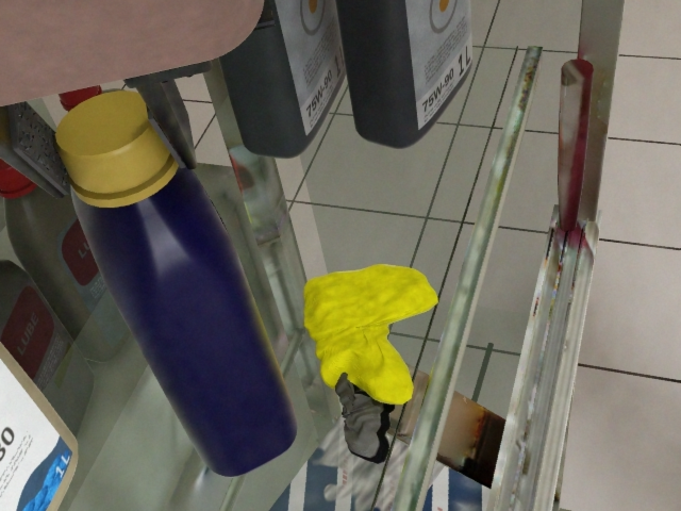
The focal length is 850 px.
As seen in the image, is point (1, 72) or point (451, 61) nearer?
point (1, 72)

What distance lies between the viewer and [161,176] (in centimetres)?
33.8

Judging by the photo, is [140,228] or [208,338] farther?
[208,338]

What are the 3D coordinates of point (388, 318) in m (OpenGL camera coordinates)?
(0.029, -0.038, -0.507)

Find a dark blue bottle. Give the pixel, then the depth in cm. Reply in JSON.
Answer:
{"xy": [182, 341], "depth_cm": 37.4}

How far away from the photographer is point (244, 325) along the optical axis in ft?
1.274

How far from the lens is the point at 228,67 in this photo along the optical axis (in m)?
0.593

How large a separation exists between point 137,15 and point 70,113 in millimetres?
138

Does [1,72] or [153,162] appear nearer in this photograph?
[1,72]

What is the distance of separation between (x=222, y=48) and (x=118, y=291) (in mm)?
152

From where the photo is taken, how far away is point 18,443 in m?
0.434

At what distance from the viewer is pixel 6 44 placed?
21.6 cm

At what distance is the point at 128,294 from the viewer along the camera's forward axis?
0.357m

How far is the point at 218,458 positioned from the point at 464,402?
474 mm

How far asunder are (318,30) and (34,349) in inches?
15.60

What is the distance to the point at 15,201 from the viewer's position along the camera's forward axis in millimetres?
762

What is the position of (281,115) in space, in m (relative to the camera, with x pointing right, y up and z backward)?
(-0.043, 0.101, -0.613)

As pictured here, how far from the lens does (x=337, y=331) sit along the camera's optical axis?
1.662 feet
